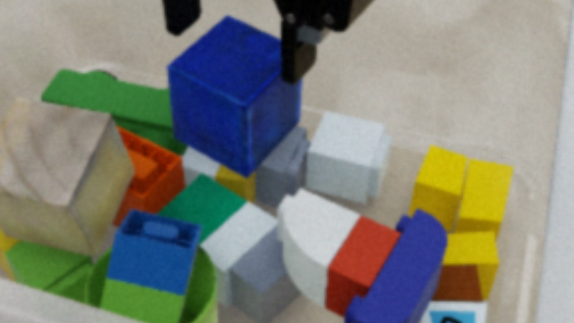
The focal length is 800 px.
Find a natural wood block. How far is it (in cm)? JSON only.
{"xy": [64, 197], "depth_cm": 34.0}
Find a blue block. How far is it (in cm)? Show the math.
Position in the image: (238, 58)
Endpoints: (188, 49), (280, 142)
Apparent size = √((280 - 188)² + (142 - 49)²) = 131 px
Physical size ≈ 7.0 cm
Distance = focal length · physical size / apparent size = 800 · 7.0 / 131 = 42.7 cm
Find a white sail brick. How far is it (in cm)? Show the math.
Position in the image: (299, 230)
Endpoints: (292, 279), (324, 198)
Apparent size = √((324 - 292)² + (279 - 198)²) = 87 px
Physical size ≈ 4.0 cm
Distance = focal length · physical size / apparent size = 800 · 4.0 / 87 = 36.8 cm
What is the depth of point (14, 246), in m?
0.383
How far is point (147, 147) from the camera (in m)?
0.422
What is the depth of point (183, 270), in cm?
31.8
